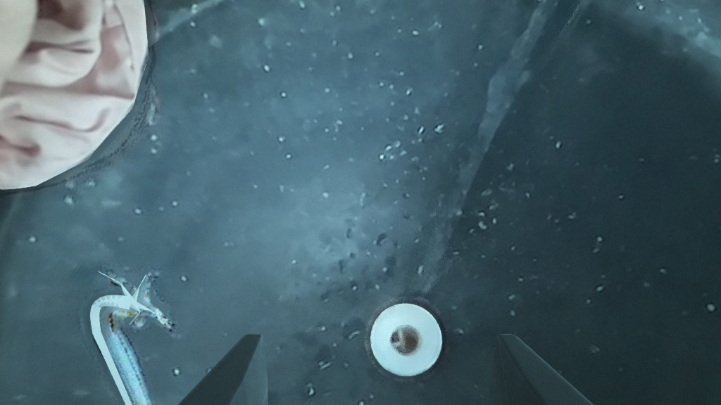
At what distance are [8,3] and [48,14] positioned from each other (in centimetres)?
2.4

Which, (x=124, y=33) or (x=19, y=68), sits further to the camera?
(x=124, y=33)

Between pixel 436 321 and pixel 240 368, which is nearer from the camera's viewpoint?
pixel 240 368

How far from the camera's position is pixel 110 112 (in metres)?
0.32

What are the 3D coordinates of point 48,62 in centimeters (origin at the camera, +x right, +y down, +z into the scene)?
(-15.3, -6.9, 31.0)

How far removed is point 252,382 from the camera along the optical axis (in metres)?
0.10

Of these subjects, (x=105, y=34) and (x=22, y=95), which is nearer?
(x=22, y=95)

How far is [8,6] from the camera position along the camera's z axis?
0.29 metres

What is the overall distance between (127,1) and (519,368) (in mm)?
327

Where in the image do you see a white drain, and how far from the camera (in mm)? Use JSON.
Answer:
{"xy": [395, 347], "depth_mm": 526}

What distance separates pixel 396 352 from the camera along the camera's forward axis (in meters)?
0.52

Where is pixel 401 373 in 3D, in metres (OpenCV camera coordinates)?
(0.034, 0.139, 0.514)

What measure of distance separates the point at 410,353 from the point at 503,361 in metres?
0.44

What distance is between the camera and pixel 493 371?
0.11 meters

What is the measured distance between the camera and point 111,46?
13.25 inches

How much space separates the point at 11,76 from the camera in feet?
0.95

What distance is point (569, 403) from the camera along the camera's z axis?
80 mm

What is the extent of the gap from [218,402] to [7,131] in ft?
0.87
